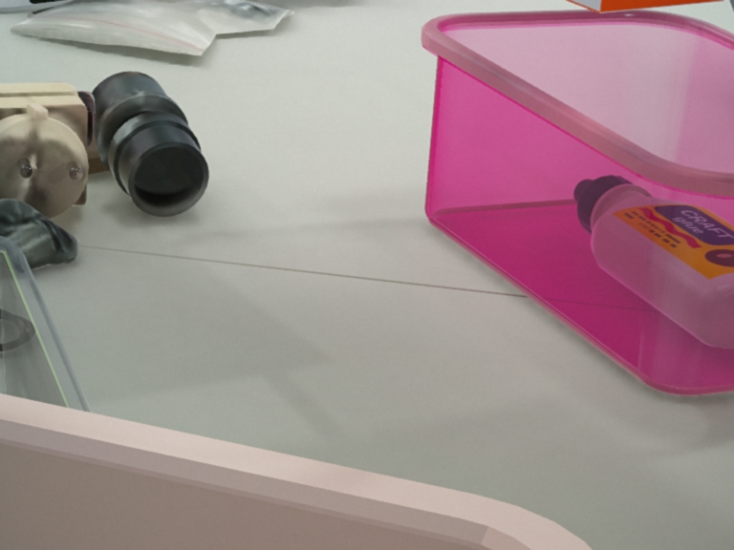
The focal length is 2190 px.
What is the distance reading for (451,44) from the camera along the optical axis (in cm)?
73.2

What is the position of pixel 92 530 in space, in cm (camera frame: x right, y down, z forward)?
(-3.7, 3.4, 29.3)

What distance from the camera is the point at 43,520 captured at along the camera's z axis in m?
0.295

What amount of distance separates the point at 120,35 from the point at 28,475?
0.685 m

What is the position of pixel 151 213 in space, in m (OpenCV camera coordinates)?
(-0.075, -0.021, 0.761)

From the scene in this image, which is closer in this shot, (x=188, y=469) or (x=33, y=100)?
(x=188, y=469)

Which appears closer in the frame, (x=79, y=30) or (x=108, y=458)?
(x=108, y=458)

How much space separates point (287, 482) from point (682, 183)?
0.355 metres

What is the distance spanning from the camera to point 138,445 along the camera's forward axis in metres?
0.288

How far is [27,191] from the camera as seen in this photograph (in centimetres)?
73.2

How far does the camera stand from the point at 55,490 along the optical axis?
292 mm

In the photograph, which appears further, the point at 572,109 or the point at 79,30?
the point at 79,30

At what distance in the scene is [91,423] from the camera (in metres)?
0.293

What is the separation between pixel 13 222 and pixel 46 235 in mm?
12

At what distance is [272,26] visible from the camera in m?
1.018

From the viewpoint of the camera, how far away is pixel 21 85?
76.4 cm

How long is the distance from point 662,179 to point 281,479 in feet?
1.171
